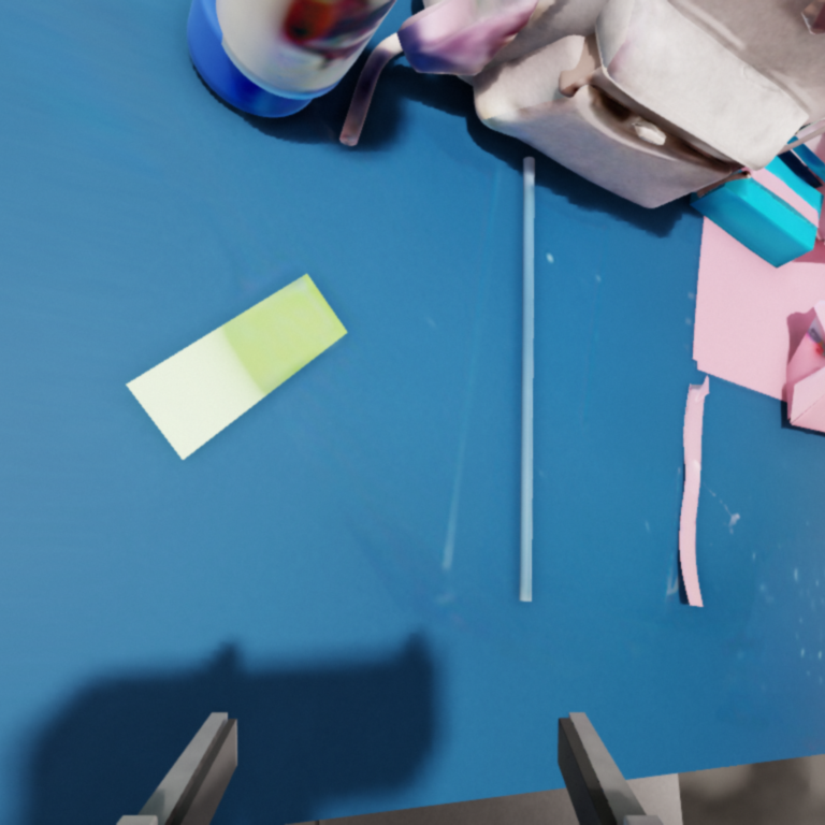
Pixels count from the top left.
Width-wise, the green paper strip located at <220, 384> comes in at 4 cm.
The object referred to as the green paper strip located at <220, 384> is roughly 11 cm long.
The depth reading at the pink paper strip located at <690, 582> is 45 cm.
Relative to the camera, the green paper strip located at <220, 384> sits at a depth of 32 cm.
